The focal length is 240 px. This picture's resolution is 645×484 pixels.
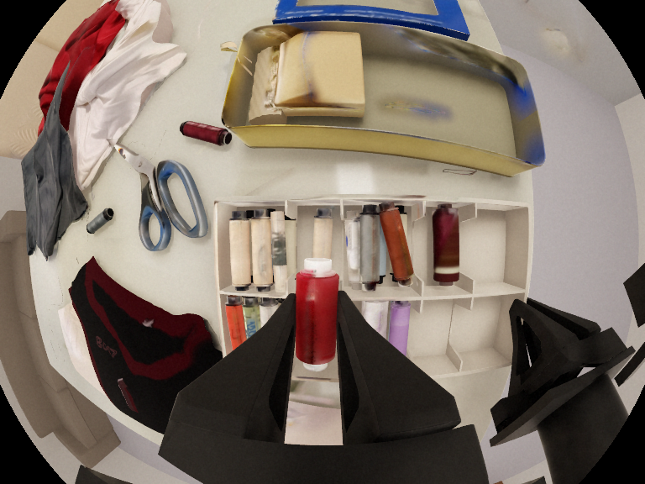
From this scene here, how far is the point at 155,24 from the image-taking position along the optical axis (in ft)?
0.530

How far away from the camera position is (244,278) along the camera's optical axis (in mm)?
170

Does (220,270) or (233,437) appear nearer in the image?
(233,437)

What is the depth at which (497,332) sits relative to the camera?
0.573 ft

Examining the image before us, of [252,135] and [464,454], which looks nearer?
[464,454]

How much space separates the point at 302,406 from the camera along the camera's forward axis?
0.643 ft

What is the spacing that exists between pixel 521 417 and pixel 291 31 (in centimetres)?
31.9

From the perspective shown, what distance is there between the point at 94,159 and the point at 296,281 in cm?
33.3

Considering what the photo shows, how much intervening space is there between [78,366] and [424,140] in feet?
2.074

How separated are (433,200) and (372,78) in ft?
0.422

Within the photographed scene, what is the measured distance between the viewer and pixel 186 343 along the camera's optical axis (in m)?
0.197

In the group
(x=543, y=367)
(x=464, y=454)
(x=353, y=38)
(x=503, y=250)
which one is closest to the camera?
(x=464, y=454)

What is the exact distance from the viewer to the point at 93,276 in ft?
0.720

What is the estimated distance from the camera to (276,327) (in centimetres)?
7.9

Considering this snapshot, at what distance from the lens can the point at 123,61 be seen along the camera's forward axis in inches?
5.99

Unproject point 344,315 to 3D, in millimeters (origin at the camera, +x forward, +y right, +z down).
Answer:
(85, 8, 27)

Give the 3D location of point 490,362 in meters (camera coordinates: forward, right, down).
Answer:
(0.153, 0.142, 0.102)
